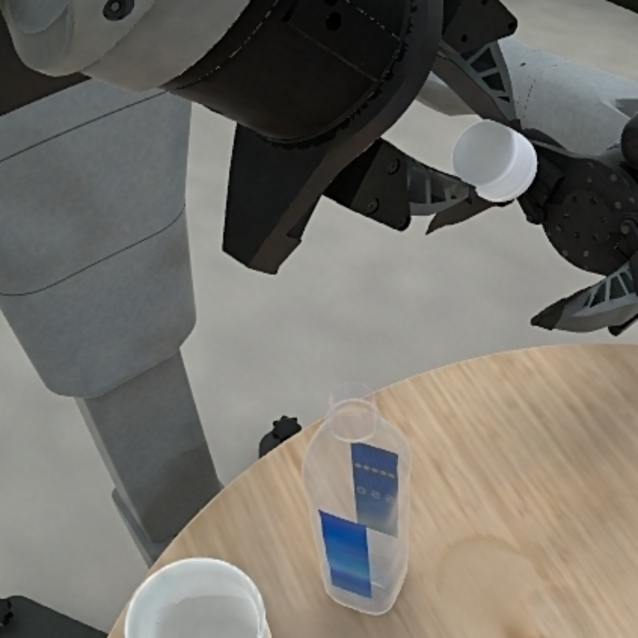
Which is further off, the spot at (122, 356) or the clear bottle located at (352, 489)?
The spot at (122, 356).
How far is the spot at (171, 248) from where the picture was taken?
590 mm.
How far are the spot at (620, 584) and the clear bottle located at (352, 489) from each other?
270 mm.
